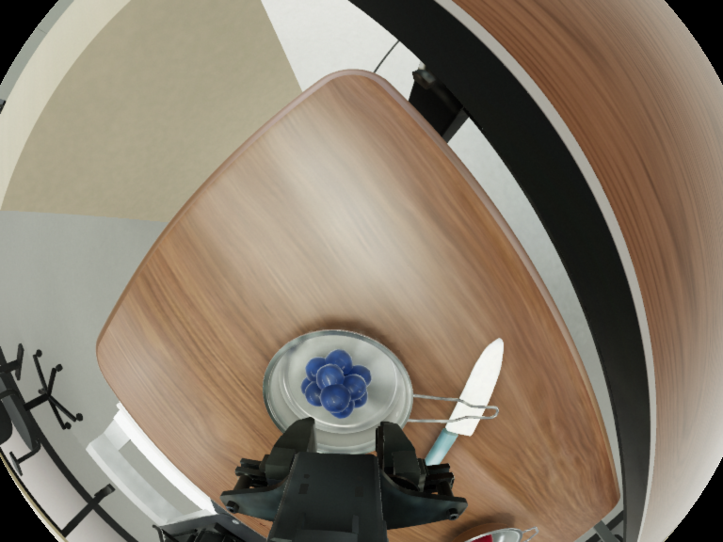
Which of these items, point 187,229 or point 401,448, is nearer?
point 401,448

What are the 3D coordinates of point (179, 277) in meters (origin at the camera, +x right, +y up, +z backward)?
(-0.141, -0.005, -0.185)

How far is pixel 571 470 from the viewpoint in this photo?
201 mm

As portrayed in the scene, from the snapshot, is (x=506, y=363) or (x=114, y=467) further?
(x=114, y=467)

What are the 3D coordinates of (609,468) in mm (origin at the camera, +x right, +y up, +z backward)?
(338, -268, -203)

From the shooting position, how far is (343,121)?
17.5cm

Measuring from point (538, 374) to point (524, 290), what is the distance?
0.076 m

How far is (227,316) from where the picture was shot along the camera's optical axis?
0.187 meters

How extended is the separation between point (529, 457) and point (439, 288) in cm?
20.6

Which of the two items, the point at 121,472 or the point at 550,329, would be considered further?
the point at 121,472

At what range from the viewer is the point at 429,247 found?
182 mm

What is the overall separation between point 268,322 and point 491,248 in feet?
0.539

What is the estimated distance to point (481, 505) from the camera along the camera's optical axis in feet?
0.667

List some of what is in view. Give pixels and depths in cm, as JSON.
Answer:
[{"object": "knife", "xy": [483, 375], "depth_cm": 18.6}, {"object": "silver container", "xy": [499, 529], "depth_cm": 18.0}]

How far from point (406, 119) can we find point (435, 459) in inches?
10.22

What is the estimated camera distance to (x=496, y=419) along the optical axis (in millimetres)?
193

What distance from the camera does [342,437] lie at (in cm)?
18.2

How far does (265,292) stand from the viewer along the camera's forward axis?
185 mm
